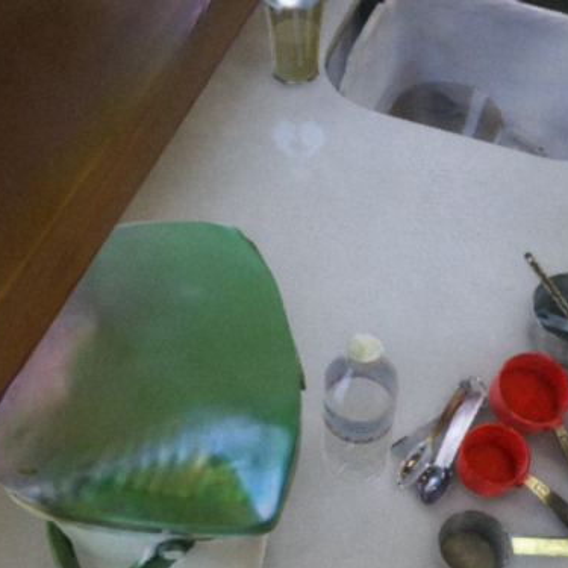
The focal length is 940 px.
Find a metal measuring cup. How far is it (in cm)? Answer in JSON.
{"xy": [479, 561], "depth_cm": 83.4}
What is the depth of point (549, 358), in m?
0.899
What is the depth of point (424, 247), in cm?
103.1
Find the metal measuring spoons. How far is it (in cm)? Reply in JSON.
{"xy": [424, 477], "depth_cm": 87.4}
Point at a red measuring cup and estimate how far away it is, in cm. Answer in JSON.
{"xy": [480, 456], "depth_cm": 88.6}
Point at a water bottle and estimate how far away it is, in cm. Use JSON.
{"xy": [356, 412], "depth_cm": 74.2}
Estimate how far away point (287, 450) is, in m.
0.647
